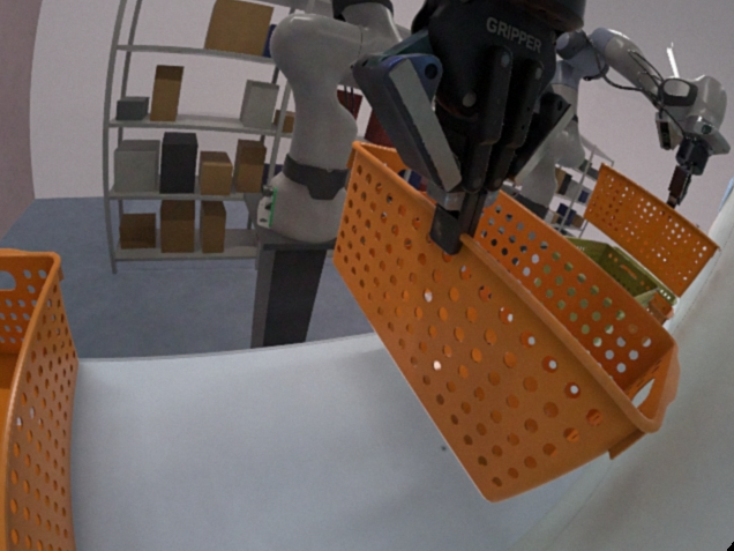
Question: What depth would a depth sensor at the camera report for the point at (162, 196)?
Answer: 1563 millimetres

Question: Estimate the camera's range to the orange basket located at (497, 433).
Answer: 150 millimetres

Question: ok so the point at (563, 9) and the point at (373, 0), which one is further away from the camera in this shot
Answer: The point at (373, 0)

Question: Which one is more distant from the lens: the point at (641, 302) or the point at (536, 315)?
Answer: The point at (641, 302)

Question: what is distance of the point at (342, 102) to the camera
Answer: 1847 millimetres

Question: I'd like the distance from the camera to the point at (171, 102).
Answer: 1349 millimetres

